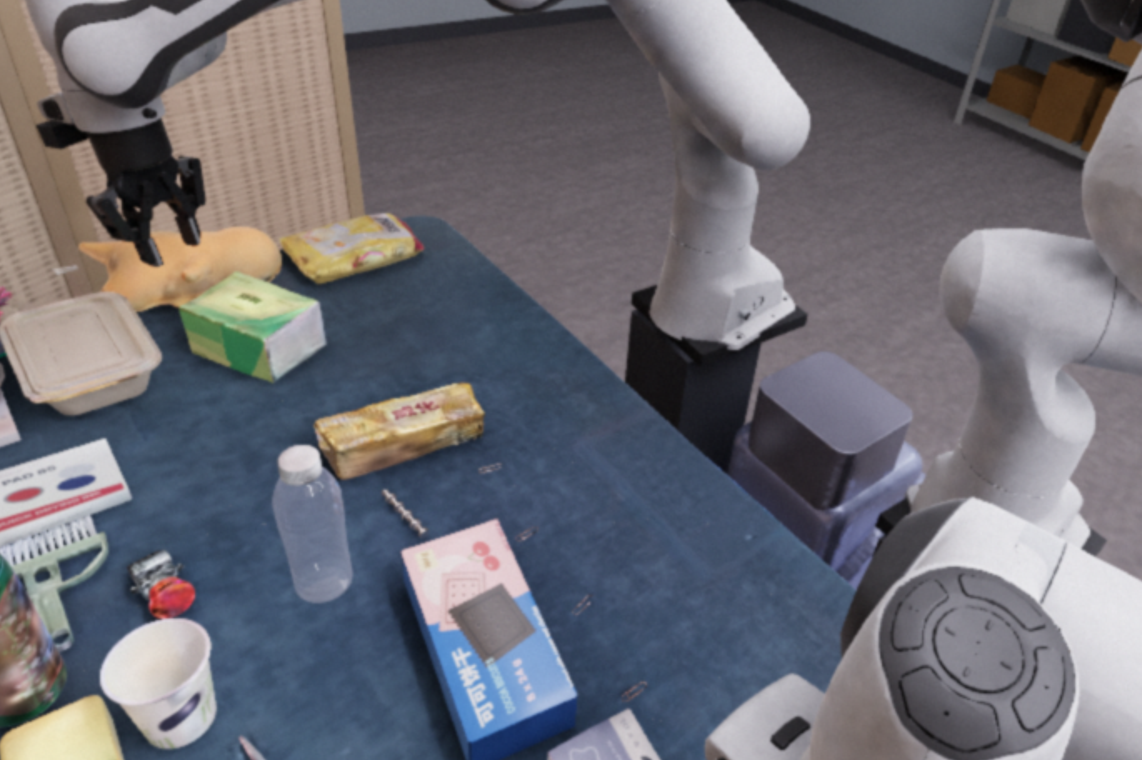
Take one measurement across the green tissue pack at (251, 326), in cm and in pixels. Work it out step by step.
Physical size ≈ 11.6 cm
Opposite edges: (236, 369), (268, 283)
Apparent size = √((268 - 236)² + (369 - 283)²) = 92 px
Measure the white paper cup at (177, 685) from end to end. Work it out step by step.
Physical size ≈ 10.2 cm
Opposite edges: (128, 633), (211, 722)
Apparent size = √((211 - 128)² + (722 - 633)²) = 122 px
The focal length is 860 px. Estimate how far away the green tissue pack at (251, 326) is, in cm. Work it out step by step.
Distance from the camera = focal length × physical size / apparent size = 860 × 11.6 / 92 = 108.4 cm
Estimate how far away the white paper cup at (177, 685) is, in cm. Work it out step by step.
Distance from the camera = focal length × physical size / apparent size = 860 × 10.2 / 122 = 71.9 cm
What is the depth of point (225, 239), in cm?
115.7
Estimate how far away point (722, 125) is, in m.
0.984
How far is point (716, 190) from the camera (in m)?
1.092
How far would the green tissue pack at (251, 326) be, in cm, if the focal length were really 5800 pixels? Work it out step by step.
Distance from the camera = focal length × physical size / apparent size = 5800 × 11.6 / 92 = 731.3 cm
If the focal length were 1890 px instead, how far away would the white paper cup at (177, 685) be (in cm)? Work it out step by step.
Distance from the camera = focal length × physical size / apparent size = 1890 × 10.2 / 122 = 158.0 cm
